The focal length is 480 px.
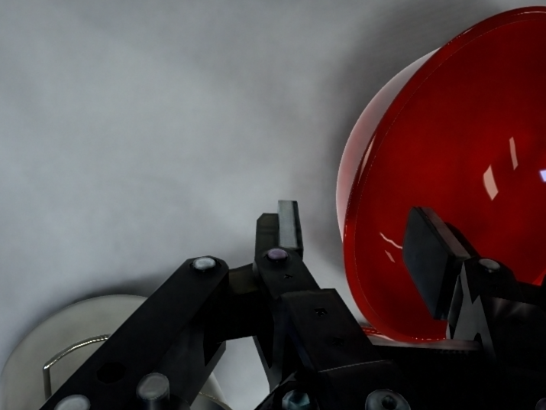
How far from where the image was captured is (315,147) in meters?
0.233

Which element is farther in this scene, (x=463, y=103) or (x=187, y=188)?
(x=463, y=103)

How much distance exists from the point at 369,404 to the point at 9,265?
172mm

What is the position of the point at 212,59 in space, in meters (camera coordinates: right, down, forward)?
(-0.025, -0.060, 0.195)

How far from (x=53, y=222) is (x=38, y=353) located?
2.02 inches

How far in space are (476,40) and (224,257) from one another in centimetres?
15.2

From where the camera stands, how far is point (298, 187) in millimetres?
238

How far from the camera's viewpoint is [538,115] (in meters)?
0.255

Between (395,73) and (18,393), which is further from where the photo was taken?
(395,73)

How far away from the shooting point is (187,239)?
22.3 cm

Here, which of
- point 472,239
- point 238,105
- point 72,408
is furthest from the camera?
point 472,239

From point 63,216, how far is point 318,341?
143mm

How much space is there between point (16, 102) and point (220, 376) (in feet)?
0.569

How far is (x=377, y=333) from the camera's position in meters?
0.296

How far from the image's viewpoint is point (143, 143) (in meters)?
0.197

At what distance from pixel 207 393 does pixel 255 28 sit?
0.146m

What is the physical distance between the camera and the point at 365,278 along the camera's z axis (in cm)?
23.6

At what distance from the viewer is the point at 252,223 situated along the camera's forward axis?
0.770 ft

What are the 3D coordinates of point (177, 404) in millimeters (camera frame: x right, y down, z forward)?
(-17, 36, 86)

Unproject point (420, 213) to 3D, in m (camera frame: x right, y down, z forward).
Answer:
(0.048, 0.003, 0.157)

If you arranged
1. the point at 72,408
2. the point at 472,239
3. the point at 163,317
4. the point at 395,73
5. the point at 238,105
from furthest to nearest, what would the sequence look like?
the point at 472,239
the point at 395,73
the point at 238,105
the point at 163,317
the point at 72,408

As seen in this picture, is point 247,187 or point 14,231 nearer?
point 14,231

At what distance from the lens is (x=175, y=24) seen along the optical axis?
18.4 cm
